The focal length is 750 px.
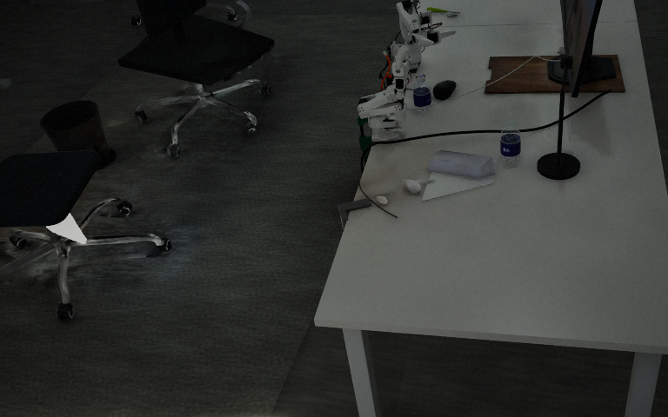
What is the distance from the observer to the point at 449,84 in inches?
100.76

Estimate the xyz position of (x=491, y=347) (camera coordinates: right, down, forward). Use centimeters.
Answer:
(54.9, 48.5, 259.2)

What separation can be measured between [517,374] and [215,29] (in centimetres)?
245.6

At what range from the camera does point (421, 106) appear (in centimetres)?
248.1

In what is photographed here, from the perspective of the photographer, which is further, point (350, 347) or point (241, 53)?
point (241, 53)

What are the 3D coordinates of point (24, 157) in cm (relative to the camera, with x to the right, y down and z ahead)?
(-132.3, -21.8, 319.1)

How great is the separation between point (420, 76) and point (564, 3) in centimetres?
65.8

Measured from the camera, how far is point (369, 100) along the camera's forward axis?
237.5 cm

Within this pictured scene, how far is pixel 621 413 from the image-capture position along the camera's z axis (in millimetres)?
2318

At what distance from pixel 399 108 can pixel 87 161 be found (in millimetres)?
1461

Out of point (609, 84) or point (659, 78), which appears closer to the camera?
point (609, 84)

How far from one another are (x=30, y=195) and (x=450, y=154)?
5.618 ft

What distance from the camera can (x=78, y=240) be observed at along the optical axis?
122.36 inches

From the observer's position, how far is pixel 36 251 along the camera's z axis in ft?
10.37

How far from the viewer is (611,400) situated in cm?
235.9

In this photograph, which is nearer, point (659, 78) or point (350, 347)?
point (350, 347)

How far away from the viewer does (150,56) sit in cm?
381.1
